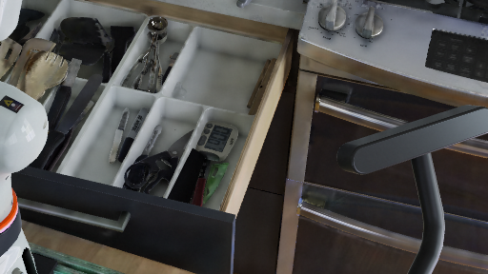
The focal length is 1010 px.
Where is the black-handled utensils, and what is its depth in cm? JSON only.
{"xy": [47, 153], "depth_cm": 176.2}
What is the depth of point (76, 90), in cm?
190.5
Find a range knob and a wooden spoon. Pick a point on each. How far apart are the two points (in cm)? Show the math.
Range knob: pixel (334, 13), depth: about 181.4 cm
Wooden spoon: pixel (40, 82), depth: about 185.9 cm
Offset in the image plane: about 54.8 cm
Depth offset = 185.9 - 181.4 = 4.5 cm
Total distance = sqrt(offset in the image plane^2 + depth offset^2) = sqrt(54.8^2 + 4.5^2) = 55.0 cm
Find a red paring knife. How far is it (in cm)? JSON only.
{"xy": [202, 180], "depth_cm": 176.7}
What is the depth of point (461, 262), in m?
2.061
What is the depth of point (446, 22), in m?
1.833
